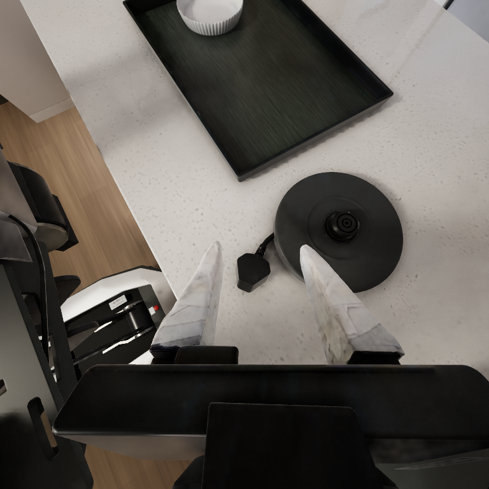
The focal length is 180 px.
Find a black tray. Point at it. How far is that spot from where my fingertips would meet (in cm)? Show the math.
Where the fingertips would meet: at (261, 248), depth: about 13.3 cm
Black tray: at (263, 116), depth: about 24.5 cm
Ahead = object depth - fingertip depth = 24.5 - 13.3 = 11.2 cm
Right of the fingertips: about 1.4 cm
Down from the fingertips: about -17.9 cm
Straight-line distance = sqrt(ahead^2 + right^2 + down^2) = sqrt(11.2^2 + 1.4^2 + (-17.9)^2) = 21.2 cm
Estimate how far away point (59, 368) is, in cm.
19.5
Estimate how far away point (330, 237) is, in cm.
19.0
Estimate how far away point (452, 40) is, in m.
0.284
